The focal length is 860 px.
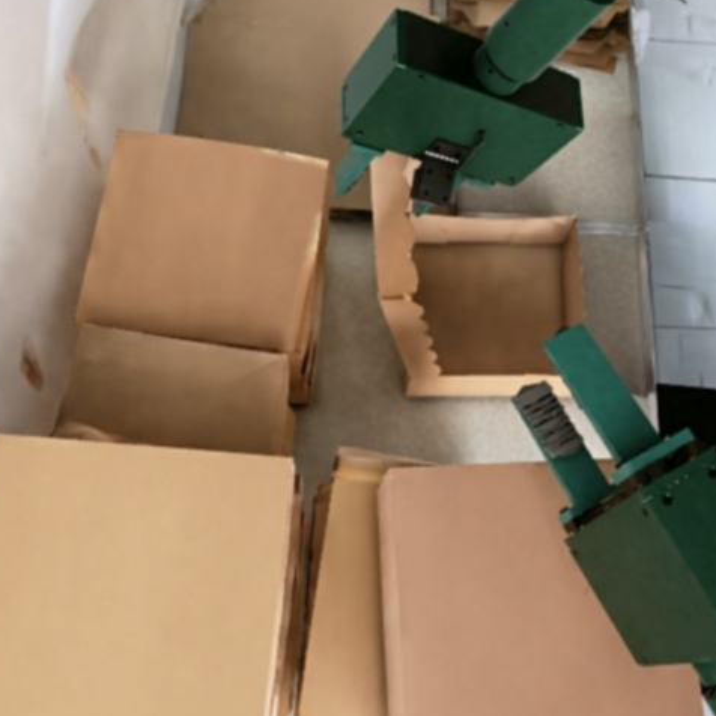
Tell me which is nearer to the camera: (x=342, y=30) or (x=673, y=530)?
(x=673, y=530)

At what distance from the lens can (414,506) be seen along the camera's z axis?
0.59 m

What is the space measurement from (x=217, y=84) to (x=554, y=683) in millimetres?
868

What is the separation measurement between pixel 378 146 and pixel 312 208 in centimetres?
21.9

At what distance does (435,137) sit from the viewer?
24.58 inches

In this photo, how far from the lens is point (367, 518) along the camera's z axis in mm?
666

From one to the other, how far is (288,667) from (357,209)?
585 millimetres

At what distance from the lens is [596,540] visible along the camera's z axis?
469mm

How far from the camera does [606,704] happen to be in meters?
0.55

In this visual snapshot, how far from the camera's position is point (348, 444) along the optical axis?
995 mm

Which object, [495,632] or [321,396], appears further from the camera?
[321,396]

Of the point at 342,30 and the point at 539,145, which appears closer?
the point at 539,145

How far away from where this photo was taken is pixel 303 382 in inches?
35.19

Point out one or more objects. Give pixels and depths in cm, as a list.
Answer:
- large box (59,635): 56.3 cm

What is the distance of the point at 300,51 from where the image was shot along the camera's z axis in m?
1.17

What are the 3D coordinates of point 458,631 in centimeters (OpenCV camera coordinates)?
(6.6, 18.2, 56.4)

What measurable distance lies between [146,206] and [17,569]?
382 mm

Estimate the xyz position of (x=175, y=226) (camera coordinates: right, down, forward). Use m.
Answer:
(-0.168, -0.121, 0.832)
